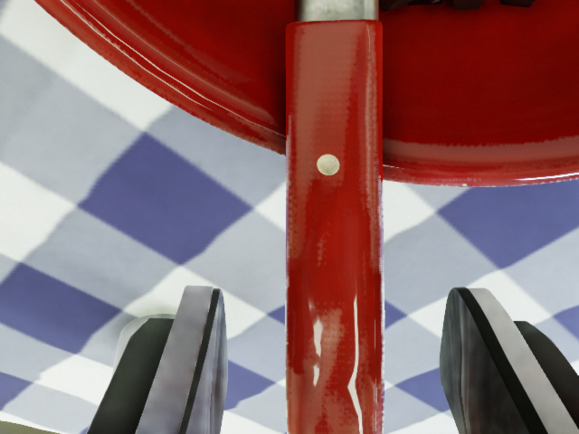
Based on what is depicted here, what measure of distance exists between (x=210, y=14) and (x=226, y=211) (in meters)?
0.095

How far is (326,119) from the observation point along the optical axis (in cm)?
7.2

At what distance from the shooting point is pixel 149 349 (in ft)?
0.256

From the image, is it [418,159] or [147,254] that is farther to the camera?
[147,254]

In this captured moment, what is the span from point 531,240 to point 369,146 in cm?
13.2

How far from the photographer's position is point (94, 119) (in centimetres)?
14.4

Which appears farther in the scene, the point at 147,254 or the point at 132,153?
the point at 147,254

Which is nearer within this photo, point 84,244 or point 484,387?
point 484,387

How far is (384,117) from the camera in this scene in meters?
0.086

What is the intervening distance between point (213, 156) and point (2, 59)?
6.0 cm

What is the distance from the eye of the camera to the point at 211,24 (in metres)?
0.079

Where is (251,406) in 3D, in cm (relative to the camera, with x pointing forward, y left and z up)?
(26.9, 2.0, -10.0)

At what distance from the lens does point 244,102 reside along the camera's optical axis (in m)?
0.077

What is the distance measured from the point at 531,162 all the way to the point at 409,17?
3.8cm

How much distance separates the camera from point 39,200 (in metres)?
0.166

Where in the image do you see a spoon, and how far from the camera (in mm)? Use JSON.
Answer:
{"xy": [336, 245], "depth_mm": 77}

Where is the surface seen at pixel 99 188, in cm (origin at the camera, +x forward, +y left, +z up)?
(16.2, 6.0, 0.9)

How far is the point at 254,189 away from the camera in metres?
0.163
